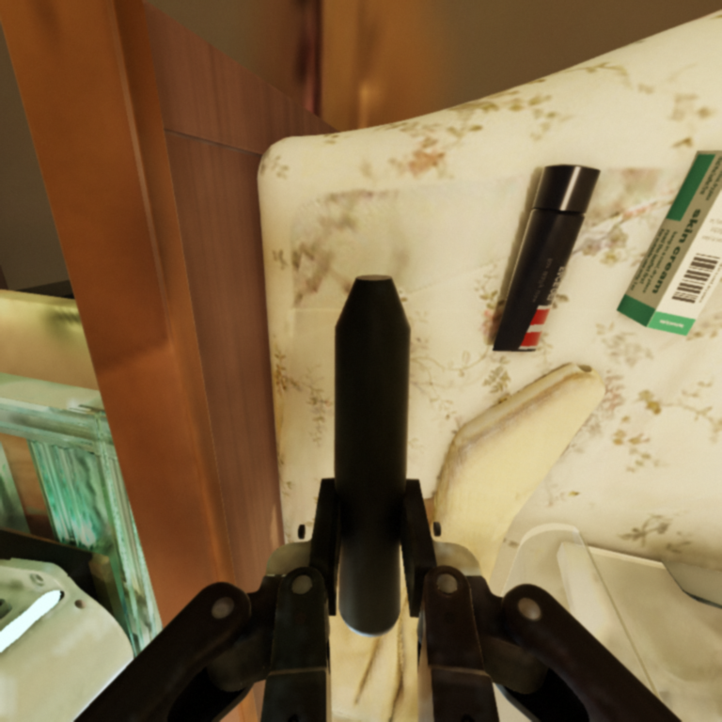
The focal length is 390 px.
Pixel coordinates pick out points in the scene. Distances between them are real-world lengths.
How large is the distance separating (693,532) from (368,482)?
367 millimetres

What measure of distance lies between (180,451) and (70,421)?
17.8 cm

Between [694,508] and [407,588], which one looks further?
[694,508]

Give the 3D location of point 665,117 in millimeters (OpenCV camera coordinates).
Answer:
(185, -148, 239)

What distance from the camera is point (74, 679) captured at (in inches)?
13.42

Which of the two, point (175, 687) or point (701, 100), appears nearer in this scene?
point (175, 687)

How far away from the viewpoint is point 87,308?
8.56 inches

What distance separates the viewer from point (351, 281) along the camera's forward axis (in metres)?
0.314

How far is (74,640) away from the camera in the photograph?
350mm

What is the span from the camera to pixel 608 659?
3.21 inches

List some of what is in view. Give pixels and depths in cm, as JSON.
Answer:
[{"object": "small box", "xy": [665, 285], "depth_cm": 24.3}, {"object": "black tube", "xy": [542, 233], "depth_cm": 24.6}, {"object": "black bottle", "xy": [374, 510], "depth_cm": 12.5}]

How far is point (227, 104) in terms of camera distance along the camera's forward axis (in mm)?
258

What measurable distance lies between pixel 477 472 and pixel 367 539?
0.649 ft

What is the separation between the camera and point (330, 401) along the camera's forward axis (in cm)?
35.4

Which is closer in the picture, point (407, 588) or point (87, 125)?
point (407, 588)

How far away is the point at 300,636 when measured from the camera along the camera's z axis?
0.086 meters

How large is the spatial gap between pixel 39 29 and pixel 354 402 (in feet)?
0.706

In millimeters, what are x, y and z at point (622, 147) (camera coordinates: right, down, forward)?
(164, -134, 245)
